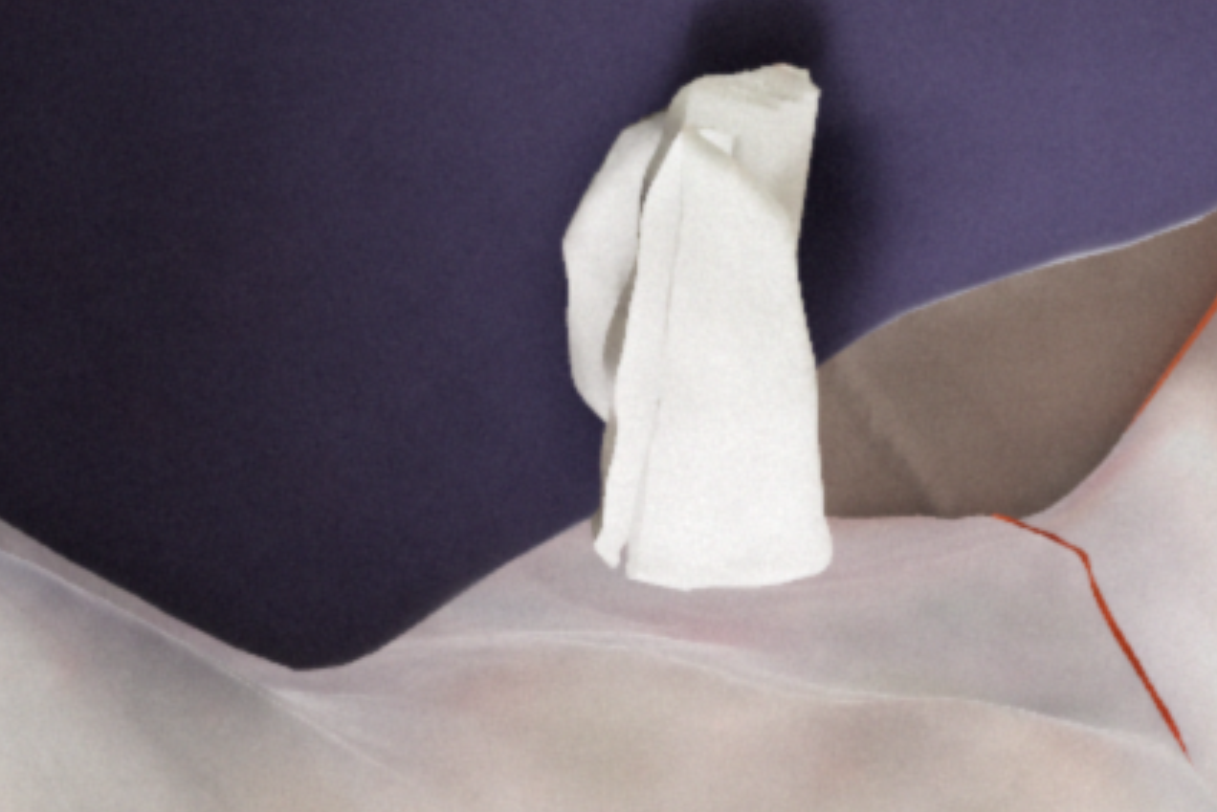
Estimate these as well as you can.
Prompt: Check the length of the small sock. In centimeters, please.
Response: Roughly 8.0 centimetres

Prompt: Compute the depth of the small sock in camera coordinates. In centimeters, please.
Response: Roughly 30.4 centimetres

